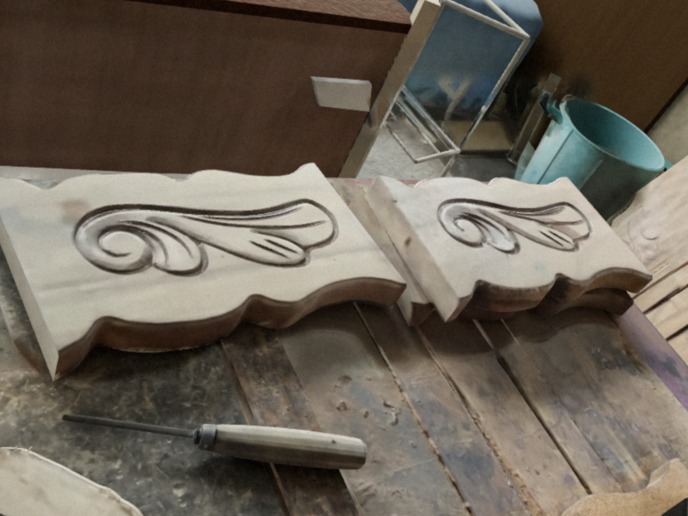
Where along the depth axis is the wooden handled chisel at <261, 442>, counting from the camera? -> Approx. 47.4 cm
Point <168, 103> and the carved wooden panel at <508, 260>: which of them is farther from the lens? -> Point <168, 103>
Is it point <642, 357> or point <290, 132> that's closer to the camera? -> Point <642, 357>
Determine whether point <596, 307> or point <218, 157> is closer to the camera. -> Point <596, 307>
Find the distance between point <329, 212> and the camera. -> Approx. 68.9 cm
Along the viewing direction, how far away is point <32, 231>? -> Approx. 52.2 cm
